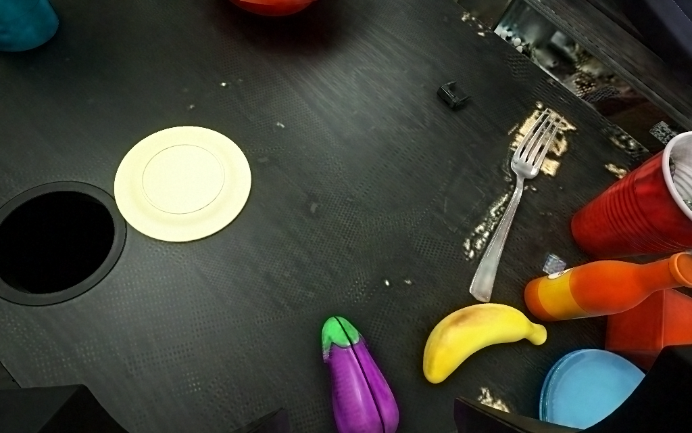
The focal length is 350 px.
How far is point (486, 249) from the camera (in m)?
0.286
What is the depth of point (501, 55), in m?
0.372
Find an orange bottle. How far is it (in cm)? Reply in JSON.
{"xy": [599, 286], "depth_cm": 21.0}
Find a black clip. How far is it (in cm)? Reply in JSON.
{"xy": [449, 96], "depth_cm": 32.6}
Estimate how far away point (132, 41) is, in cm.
30.4
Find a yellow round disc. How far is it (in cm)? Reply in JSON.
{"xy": [160, 194], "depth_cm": 25.2}
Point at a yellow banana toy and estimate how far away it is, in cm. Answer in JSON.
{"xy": [482, 326], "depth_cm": 23.1}
